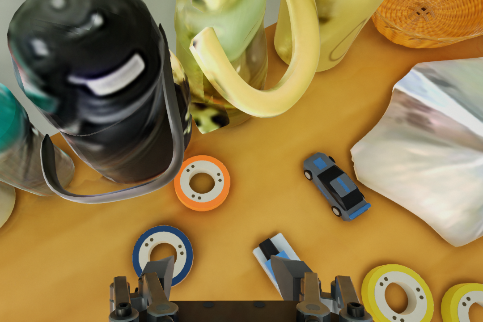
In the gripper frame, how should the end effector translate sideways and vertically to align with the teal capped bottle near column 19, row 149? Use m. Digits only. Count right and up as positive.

(-0.148, 0.075)

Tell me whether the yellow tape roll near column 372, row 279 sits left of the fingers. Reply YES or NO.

NO.

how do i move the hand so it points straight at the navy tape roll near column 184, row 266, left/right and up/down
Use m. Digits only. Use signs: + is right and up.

(-0.029, -0.024)

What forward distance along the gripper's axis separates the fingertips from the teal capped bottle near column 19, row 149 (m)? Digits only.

0.015

